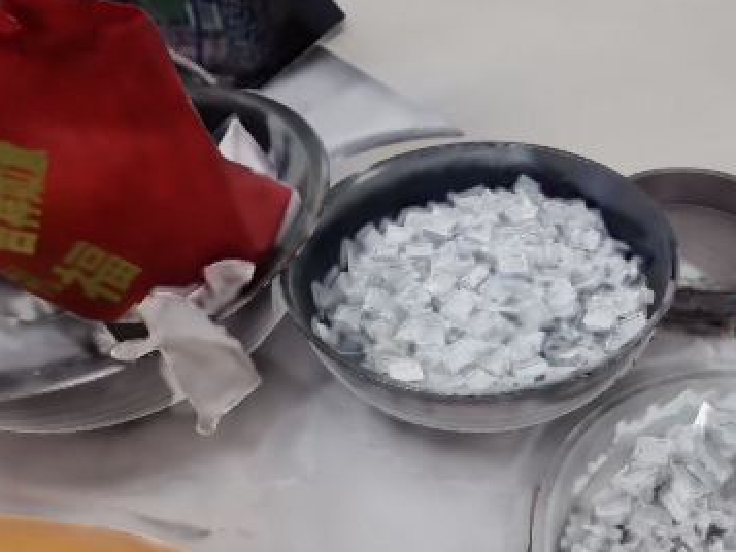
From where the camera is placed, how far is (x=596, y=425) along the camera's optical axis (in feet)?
1.467

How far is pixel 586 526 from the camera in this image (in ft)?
1.362

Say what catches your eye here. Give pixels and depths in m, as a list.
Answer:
- red bag (9, 104): 0.450 m
- crumpled white tissue (184, 328): 0.457 m

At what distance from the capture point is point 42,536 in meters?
0.401

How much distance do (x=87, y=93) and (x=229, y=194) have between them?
0.299 ft

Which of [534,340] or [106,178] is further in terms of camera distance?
[534,340]

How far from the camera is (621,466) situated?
45.9cm

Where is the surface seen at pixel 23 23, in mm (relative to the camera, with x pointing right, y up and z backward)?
(-186, 138, -445)

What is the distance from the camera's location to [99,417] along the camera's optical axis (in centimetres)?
51.6

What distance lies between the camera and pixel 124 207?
458 millimetres

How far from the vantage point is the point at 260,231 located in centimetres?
49.1

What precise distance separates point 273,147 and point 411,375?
0.293 meters

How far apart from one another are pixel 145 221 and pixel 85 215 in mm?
32

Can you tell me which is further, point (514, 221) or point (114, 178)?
point (514, 221)

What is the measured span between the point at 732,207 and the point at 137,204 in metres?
0.472

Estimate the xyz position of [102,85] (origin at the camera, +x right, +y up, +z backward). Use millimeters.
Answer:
(-143, 104, -438)

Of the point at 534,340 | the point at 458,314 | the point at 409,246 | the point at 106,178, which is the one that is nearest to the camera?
the point at 106,178

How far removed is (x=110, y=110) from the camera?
443 millimetres
